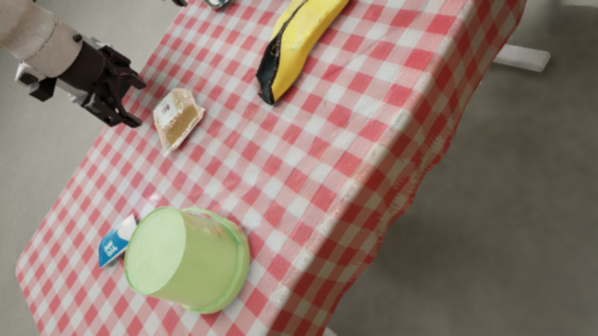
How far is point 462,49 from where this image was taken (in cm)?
60.3

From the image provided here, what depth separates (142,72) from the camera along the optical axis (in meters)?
1.015

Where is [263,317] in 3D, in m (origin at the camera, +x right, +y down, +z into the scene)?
(-0.048, 0.207, 0.568)

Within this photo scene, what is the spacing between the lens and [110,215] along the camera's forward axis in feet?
2.812

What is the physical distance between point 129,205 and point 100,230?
0.090 meters

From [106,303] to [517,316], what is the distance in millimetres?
944

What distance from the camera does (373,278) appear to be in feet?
4.121

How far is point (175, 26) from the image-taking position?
101.4cm

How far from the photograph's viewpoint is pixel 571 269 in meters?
1.000

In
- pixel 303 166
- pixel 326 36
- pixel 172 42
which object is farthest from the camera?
pixel 172 42

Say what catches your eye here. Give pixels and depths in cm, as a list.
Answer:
- green plastic bucket [161, 264]: 54.7 cm
- wrapped pastry packet [180, 107]: 78.8 cm

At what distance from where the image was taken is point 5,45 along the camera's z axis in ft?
1.941

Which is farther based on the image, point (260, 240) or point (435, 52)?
point (260, 240)

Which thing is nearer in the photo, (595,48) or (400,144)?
(400,144)

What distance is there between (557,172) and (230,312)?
953 mm

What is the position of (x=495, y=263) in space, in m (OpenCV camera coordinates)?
(0.523, 0.254, 1.093)

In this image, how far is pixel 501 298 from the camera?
1.056m

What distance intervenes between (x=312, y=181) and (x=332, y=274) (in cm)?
14.4
